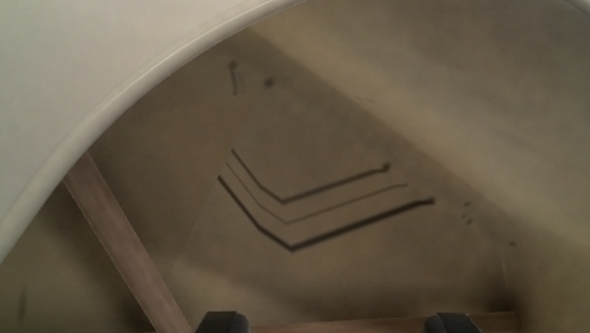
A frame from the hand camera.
[request] How far apart are the spot at pixel [256, 286] and the spot at pixel [94, 42] in real space, point to point, in meters?
[reply] Somewhere around 0.185 meters.
[request] How far apart are the spot at pixel [287, 66] and the spot at pixel [62, 136] in real space, point to point, in meters?
[reply] Somewhere around 0.173 meters.
[request] How far apart are the spot at pixel [170, 158] and the spot at pixel [281, 154] in real space, point to point, in meters?
[reply] Somewhere around 0.033 meters.
[request] camera to the spot at pixel [170, 158] longer than camera to the spot at pixel [62, 136]? Answer yes or no.
[reply] Yes
[request] Estimate depth: the spot at pixel [256, 286]. Answer in meters.
[reply] Maybe 0.277 meters.
[request] Estimate the camera's range to the spot at pixel [94, 42]. Answer in meters.
[reply] Roughly 0.098 meters.
[request] Depth to the spot at pixel [281, 154], please. Answer in meters.
[reply] Depth: 0.267 meters.
